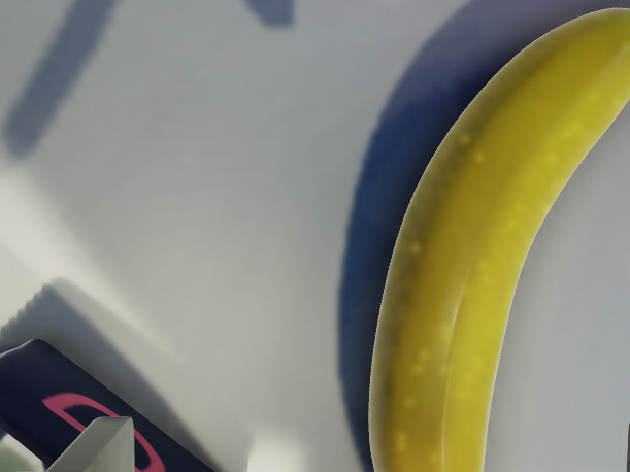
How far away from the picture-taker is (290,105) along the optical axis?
32.6cm

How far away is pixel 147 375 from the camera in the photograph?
33.5 cm

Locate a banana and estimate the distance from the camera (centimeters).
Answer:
[537,109], 28.9 centimeters

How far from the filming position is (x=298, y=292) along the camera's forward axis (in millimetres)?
332

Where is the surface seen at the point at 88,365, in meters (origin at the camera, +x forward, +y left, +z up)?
(0.335, 0.071, -0.040)

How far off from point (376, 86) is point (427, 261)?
0.06 m

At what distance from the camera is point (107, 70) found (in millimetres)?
326

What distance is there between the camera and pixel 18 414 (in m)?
0.26

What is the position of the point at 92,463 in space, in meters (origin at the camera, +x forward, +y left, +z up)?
(0.157, 0.033, -0.033)

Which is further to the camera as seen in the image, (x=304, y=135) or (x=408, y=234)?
(x=304, y=135)

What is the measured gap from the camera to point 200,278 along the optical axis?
0.33 metres

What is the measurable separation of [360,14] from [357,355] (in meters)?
0.10

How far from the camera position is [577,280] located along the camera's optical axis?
33.0cm

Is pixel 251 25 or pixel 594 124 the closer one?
pixel 594 124

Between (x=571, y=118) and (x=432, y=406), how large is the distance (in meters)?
0.09

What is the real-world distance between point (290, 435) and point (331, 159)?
0.09 metres

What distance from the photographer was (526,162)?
288 mm
